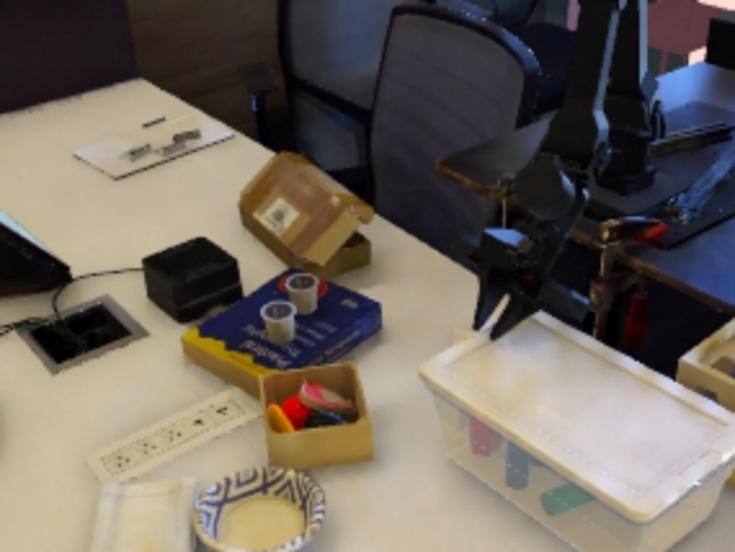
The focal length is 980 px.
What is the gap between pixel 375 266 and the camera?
1.648 meters

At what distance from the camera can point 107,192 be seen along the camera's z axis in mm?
1942

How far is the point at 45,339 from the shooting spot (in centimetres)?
154.2

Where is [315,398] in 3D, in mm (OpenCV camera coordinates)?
(-67, 158, 1256)

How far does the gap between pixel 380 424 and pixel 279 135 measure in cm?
174.8

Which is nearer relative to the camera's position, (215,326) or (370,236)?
(215,326)

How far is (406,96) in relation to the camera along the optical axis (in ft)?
6.707

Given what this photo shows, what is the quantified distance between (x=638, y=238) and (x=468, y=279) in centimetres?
31.0

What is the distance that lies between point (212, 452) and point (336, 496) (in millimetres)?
185

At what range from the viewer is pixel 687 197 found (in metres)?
1.411

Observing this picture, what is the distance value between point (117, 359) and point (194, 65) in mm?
1666

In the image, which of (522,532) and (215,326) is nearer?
(522,532)

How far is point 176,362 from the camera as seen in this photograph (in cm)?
143.4

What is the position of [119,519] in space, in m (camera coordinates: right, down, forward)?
(-0.291, 0.286, 1.131)

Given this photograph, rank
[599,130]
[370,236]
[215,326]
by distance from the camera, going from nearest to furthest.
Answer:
1. [599,130]
2. [215,326]
3. [370,236]

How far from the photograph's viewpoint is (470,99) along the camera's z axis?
1912 millimetres

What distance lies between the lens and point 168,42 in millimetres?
2849
